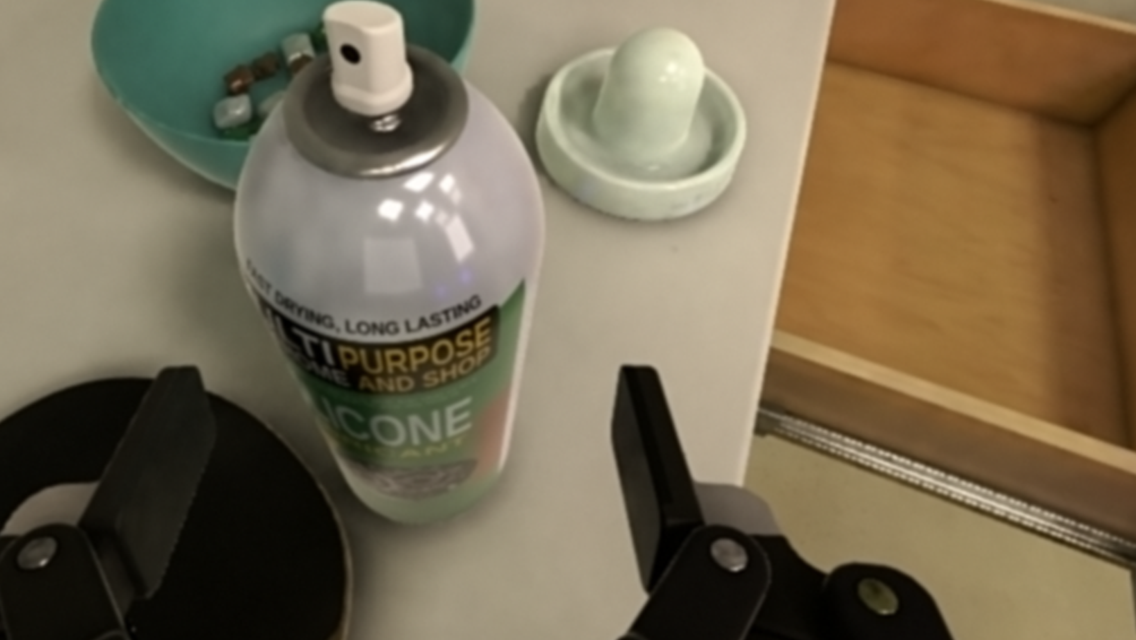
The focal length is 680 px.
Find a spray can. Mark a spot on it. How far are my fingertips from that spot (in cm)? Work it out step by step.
Where the fingertips would meet: pixel (414, 360), depth ≈ 15.2 cm
Spray can: pixel (350, 194), depth ≈ 11.1 cm
Ahead = object depth - fingertip depth = 11.1 - 15.2 = -4.1 cm
Right of the fingertips ≈ -0.7 cm
Down from the fingertips ≈ -3.3 cm
Distance = sqrt(ahead^2 + right^2 + down^2) = sqrt((-4.1)^2 + (-0.7)^2 + (-3.3)^2) = 5.3 cm
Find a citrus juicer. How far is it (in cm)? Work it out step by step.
Pixel: (654, 142)
Edges: (548, 170), (732, 93)
Size in the image = sqrt((732 - 548)^2 + (170 - 93)^2) = 199 px
Physical size ≈ 10.1 cm
Distance = focal length * physical size / size in the image = 680 * 10.1 / 199 = 34.5 cm
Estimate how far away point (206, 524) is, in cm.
23.2
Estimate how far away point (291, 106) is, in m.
0.115
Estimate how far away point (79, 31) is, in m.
0.396
